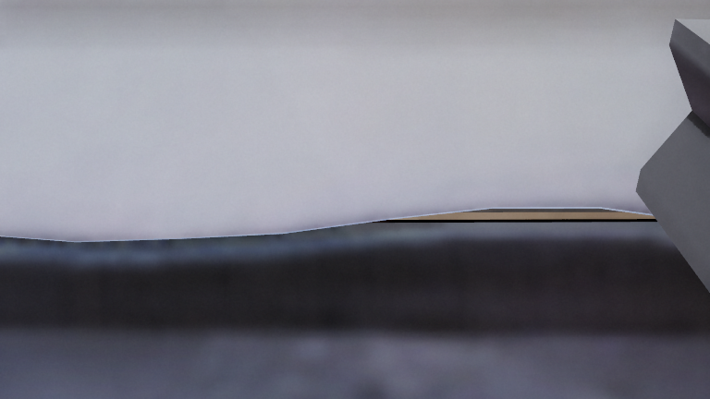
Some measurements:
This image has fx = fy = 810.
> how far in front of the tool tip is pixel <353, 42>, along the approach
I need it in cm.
7.0 centimeters ahead.
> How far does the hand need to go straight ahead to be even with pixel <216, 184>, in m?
Roughly 0.053 meters.
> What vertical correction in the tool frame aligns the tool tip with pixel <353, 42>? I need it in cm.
Move 2.0 centimeters down.
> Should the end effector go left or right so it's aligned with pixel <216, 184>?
Left, as far as I can tell.
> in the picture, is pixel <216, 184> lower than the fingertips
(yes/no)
Yes.
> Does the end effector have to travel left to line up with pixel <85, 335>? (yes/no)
Yes
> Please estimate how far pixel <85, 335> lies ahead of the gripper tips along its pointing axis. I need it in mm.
Looks like 39 millimeters.
